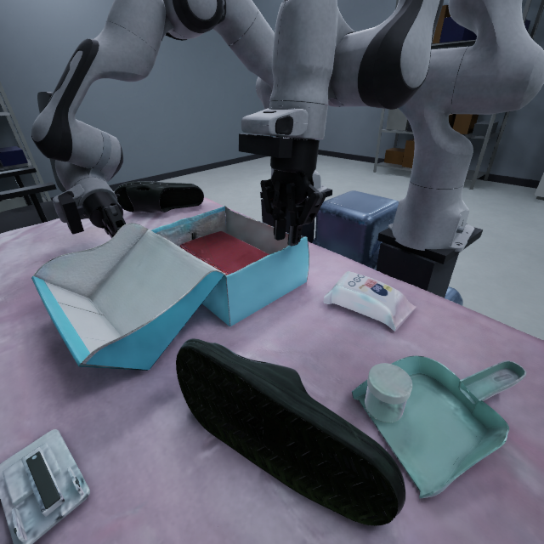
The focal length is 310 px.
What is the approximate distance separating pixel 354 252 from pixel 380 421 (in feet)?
2.035

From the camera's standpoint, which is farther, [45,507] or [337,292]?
[337,292]

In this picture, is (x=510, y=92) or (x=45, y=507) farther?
(x=510, y=92)

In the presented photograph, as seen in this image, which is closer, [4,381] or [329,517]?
[329,517]

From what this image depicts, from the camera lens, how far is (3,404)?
41.7cm

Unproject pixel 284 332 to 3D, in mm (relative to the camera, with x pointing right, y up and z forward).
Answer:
(21, -103, 515)

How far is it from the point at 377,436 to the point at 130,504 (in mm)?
277

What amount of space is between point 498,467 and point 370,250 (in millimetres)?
650

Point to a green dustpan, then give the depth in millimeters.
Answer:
[455,422], 366 millimeters

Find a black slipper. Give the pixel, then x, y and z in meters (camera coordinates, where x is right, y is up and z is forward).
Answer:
[246, 392], at (-0.027, -0.125, 0.318)

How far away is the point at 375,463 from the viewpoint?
10.40 inches

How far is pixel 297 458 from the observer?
0.302 meters

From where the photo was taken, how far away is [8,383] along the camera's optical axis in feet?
1.464

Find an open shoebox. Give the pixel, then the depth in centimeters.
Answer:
[150, 272], 57.0 centimeters

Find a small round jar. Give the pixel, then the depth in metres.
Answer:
[380, 412], 0.362 metres

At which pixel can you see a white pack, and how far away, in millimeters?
(388, 306), 510 millimeters

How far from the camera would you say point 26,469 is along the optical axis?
12.54 inches

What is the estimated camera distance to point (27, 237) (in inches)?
35.07

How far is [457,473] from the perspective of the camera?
0.311 m

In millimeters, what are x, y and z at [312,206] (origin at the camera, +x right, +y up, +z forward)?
(63, 102, 475)

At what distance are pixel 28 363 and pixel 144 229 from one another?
0.307 meters

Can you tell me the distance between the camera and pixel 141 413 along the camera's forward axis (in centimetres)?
39.7
